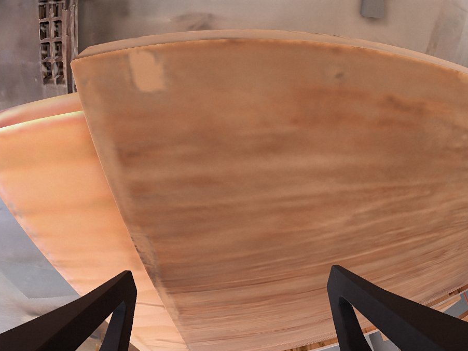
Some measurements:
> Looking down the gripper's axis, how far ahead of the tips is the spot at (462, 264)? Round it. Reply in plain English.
The approach depth from the fingertips to the spot at (462, 264) is about 8 cm.
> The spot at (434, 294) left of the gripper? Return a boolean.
false
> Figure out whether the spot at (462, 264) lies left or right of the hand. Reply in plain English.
Relative to the end effector, the spot at (462, 264) falls on the right.
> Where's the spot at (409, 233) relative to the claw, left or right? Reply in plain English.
In this image, the spot at (409, 233) sits on the gripper's right.
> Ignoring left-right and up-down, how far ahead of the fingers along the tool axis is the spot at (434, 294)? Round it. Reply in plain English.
In the pointing direction, the distance still to close between the jaws and the spot at (434, 294) is 11 cm.
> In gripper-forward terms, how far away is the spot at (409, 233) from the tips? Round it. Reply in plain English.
Counting only the direction the gripper points, the spot at (409, 233) is ahead of the jaw tips by 2 cm.
